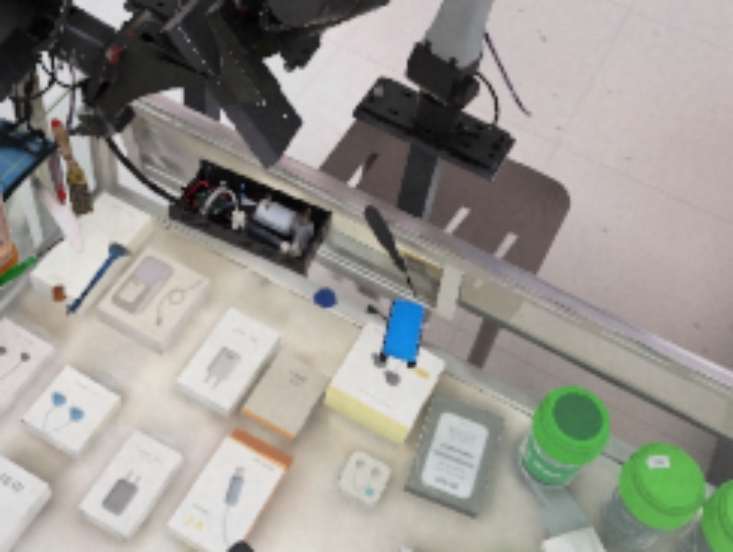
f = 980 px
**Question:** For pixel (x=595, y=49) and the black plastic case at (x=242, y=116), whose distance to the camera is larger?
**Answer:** Pixel (x=595, y=49) is further.

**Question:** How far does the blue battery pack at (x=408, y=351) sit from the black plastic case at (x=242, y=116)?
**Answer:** About 0.32m apart.

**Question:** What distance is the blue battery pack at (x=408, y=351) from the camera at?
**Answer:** Depth: 1.11m.

